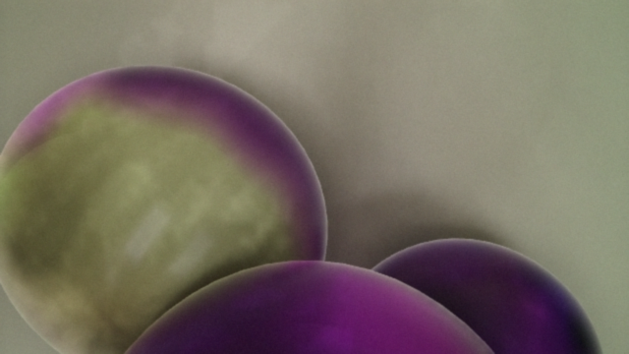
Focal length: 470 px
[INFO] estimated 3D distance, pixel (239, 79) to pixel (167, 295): 7.8 cm.
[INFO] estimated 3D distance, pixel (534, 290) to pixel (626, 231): 7.1 cm.
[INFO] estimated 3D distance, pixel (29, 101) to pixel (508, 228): 15.8 cm.
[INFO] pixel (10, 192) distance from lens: 9.3 cm.
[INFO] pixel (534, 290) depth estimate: 11.4 cm.
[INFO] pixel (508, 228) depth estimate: 15.7 cm.
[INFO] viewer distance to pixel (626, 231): 16.0 cm.
